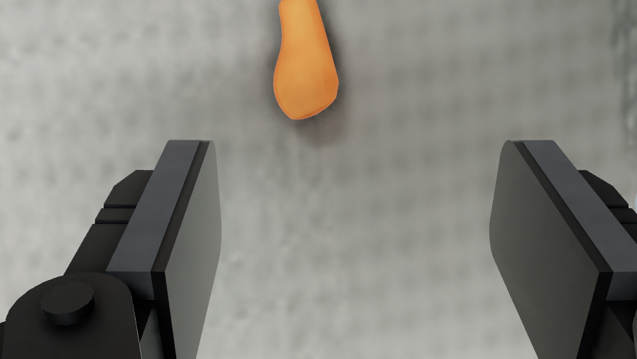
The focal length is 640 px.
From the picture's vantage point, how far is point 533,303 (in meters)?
0.092

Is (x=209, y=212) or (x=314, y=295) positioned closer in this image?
(x=209, y=212)

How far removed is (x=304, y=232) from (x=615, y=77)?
9.5 centimetres

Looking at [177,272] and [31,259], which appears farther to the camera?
[31,259]

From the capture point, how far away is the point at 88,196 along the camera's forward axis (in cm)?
17.4

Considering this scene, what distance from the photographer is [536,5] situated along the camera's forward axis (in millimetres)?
171

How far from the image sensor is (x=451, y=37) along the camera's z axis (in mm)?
171

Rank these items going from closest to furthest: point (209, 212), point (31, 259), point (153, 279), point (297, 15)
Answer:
point (153, 279) → point (209, 212) → point (297, 15) → point (31, 259)

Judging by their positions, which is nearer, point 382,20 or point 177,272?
point 177,272

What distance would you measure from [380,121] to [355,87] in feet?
0.039

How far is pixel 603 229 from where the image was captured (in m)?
0.079

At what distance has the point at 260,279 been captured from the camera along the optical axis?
0.182 meters

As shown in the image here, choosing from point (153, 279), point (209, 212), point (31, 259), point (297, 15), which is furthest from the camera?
point (31, 259)

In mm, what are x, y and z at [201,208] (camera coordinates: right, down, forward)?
(-17, 4, 93)

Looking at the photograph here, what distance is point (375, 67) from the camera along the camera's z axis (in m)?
0.172

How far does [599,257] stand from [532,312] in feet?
0.069

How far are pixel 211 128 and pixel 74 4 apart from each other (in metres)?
0.047

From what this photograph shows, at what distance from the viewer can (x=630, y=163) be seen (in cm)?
18.1

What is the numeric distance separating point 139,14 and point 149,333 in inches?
4.53

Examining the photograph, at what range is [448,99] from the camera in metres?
0.174

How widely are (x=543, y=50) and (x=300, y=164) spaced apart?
0.072 meters

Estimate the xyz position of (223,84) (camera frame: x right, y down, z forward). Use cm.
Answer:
(-2.5, -2.5, 17.0)

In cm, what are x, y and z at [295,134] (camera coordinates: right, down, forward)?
(-0.6, -1.2, 17.4)
